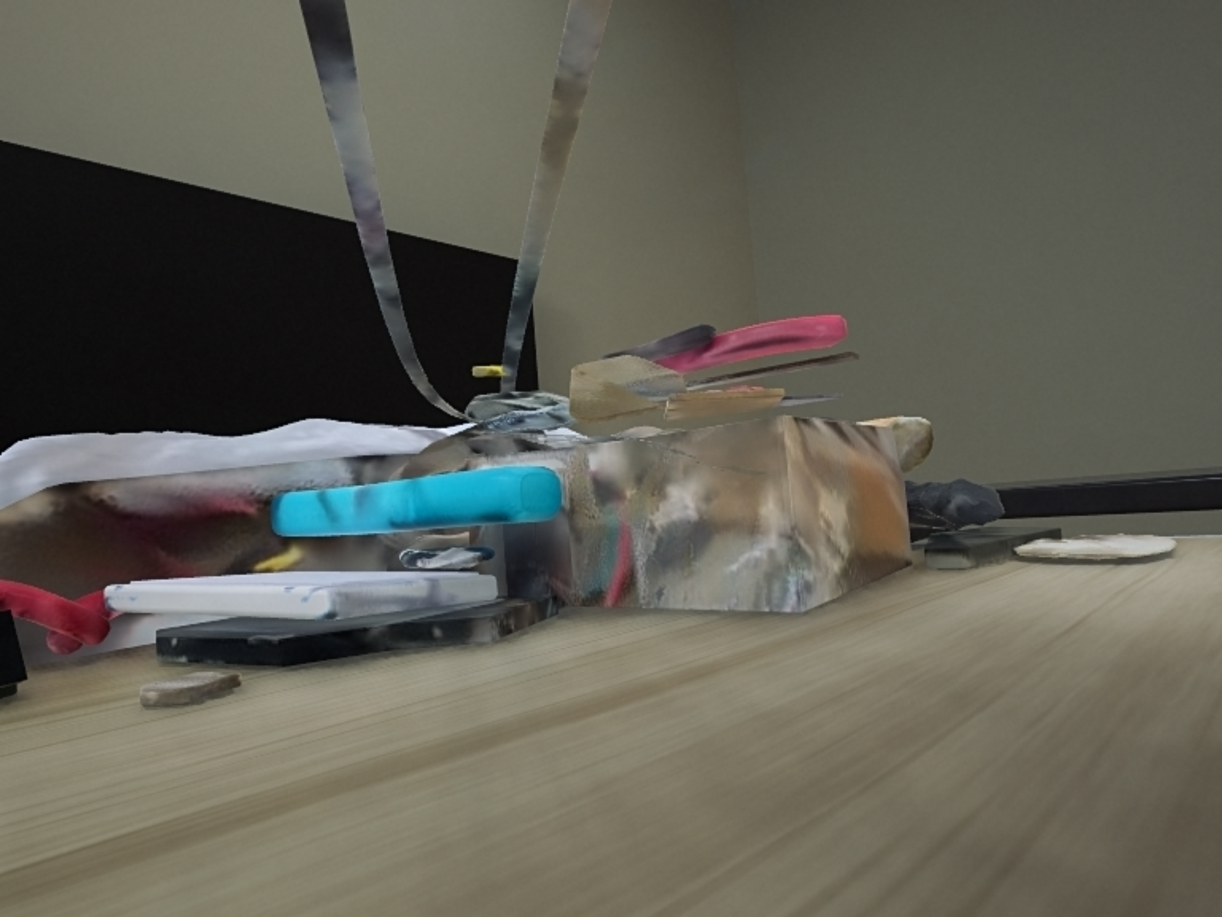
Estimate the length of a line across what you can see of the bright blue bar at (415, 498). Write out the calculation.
Real size ~ 1.6 cm
Edges: (414, 479), (418, 530)
Apparent size = sqrt((418 - 414)**2 + (530 - 479)**2) = 51 px
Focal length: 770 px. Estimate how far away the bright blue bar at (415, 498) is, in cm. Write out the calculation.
Depth = focal length * real size / apparent size = 770 * 1.6 / 51 = 24.2 cm
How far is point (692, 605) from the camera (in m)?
0.241
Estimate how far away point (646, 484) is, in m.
0.252
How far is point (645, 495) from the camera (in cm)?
25.2
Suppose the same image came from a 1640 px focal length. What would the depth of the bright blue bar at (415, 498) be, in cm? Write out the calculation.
Depth = focal length * real size / apparent size = 1640 * 1.6 / 51 = 51.5 cm
